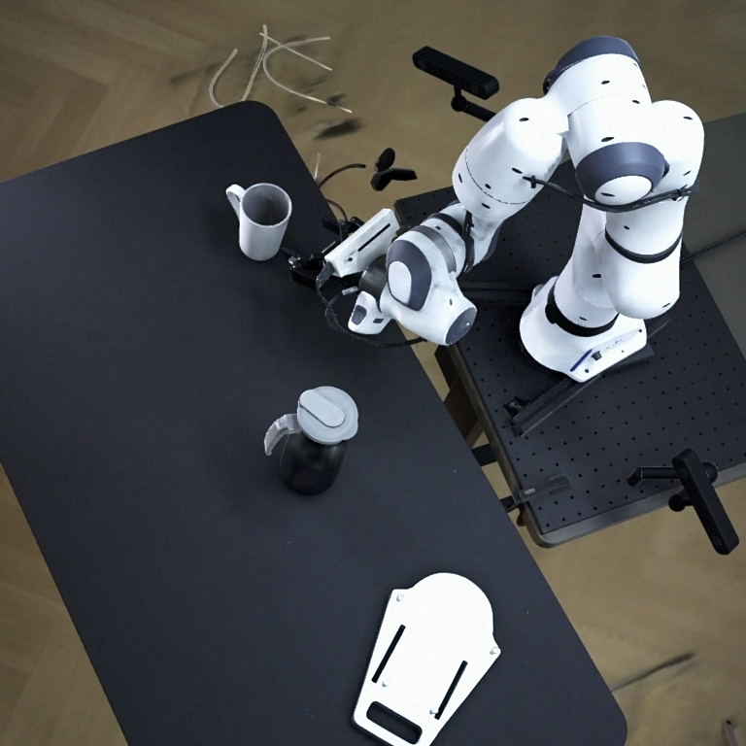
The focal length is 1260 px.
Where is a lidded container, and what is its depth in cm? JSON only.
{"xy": [322, 461], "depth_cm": 187.3}
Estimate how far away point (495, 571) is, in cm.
200.8
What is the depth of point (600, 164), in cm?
150.3
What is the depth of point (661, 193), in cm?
160.6
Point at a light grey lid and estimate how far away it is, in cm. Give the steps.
Position in the image: (320, 405)
Edge pixels: (297, 415), (357, 415)
Span in the image = 357 - 297 = 60 px
Real span ≈ 8.7 cm
Distance from the camera = focal length · real span / span in the image = 1260 · 8.7 / 60 = 182.7 cm
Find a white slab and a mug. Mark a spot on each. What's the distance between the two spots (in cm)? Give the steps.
White slab: pixel (430, 621), depth ≈ 193.5 cm
Mug: pixel (263, 231), depth ≈ 206.2 cm
Difference in the image plane ≈ 66.7 cm
Depth difference = 206.2 - 193.5 = 12.7 cm
Straight-line distance = √(difference in the image plane² + depth difference²) = √(66.7² + 12.7²) = 67.9 cm
